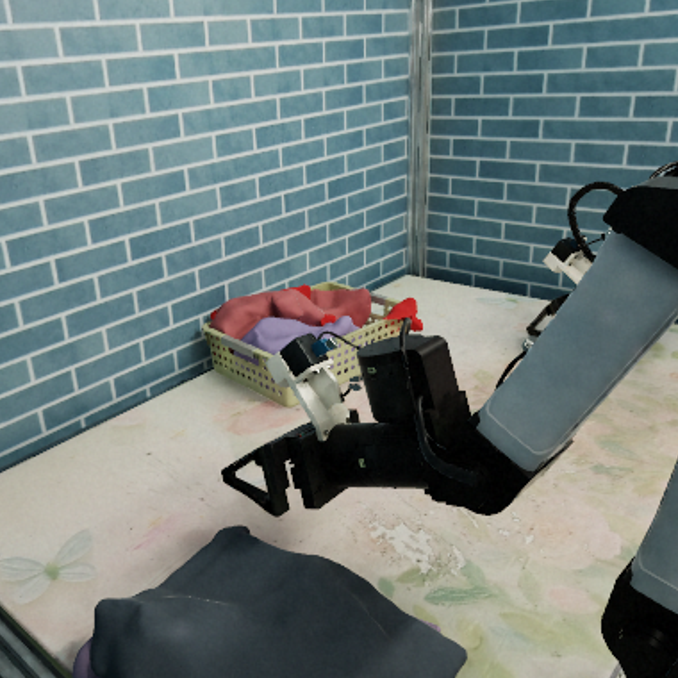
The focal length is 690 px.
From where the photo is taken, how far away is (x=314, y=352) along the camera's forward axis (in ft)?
2.057

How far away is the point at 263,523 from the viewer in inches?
30.35

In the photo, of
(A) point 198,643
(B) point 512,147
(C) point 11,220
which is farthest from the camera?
(B) point 512,147

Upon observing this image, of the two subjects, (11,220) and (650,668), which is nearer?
(650,668)

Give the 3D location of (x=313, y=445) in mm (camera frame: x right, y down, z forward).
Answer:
(-24, 93, 611)

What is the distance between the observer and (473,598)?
0.673m

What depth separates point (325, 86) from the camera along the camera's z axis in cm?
125.5

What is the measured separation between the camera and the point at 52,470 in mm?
867

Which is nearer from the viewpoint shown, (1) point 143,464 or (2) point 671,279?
(2) point 671,279

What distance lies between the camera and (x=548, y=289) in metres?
1.471

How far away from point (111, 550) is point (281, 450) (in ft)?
0.880

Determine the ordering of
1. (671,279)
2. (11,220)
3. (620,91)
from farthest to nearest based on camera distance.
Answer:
(620,91)
(11,220)
(671,279)

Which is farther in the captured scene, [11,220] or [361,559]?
[11,220]

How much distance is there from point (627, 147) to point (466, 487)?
0.980 m

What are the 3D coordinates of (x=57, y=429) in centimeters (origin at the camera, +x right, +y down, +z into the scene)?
(-40.7, 13.1, 95.8)

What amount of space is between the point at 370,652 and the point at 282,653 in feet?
0.216

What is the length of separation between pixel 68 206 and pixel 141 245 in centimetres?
13.7

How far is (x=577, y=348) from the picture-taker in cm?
45.2

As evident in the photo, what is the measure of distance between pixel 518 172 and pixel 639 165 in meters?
0.218

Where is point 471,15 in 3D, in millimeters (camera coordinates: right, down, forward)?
(248, -619, 1373)

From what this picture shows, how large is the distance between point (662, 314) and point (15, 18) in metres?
0.767

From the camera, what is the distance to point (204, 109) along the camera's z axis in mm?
1041

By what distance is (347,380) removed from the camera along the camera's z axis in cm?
108.4
